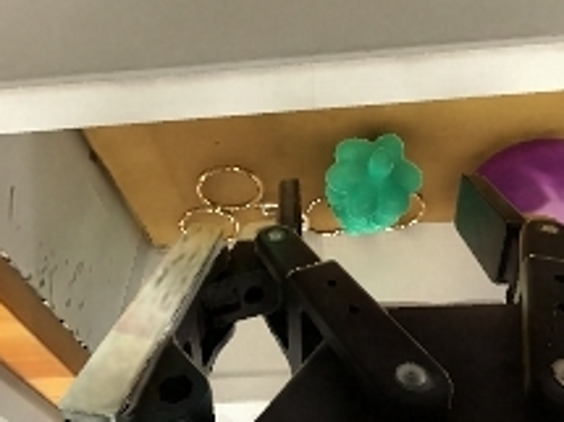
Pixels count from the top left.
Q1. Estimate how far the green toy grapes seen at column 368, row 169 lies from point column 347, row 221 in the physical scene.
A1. About 28 millimetres apart.

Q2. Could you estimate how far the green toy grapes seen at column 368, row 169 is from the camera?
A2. Roughly 190 millimetres from the viewpoint.

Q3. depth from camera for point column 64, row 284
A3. Maybe 184 millimetres.

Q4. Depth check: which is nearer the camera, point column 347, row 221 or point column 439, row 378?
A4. I'd say point column 439, row 378.

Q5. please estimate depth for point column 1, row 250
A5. 148 millimetres from the camera.

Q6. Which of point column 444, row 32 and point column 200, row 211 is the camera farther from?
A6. Probably point column 200, row 211.

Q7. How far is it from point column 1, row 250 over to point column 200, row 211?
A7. 114 millimetres or so.

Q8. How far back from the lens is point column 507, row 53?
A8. Maybe 98 millimetres.

